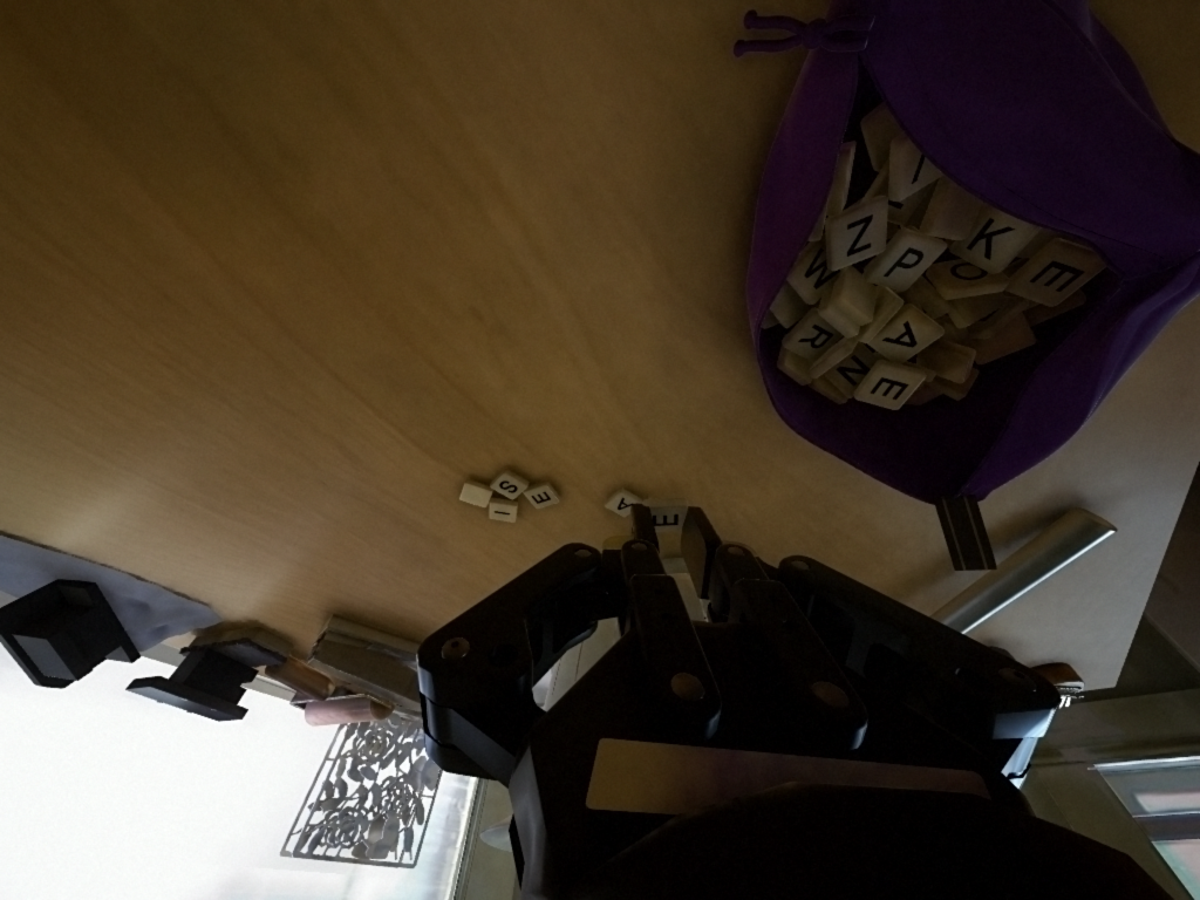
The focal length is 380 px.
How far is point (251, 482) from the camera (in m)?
0.267
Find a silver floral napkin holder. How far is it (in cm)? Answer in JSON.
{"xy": [388, 826], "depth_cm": 49.6}
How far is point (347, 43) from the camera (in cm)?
12.7
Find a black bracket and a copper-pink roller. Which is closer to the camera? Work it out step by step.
Black bracket: pixel (72, 631), depth ≈ 34.3 cm
Copper-pink roller: pixel (321, 699), depth ≈ 46.8 cm
Compare the depths: 34.3 < 46.8
Closer: black bracket
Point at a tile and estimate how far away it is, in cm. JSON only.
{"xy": [911, 328], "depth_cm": 15.2}
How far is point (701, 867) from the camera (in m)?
0.033
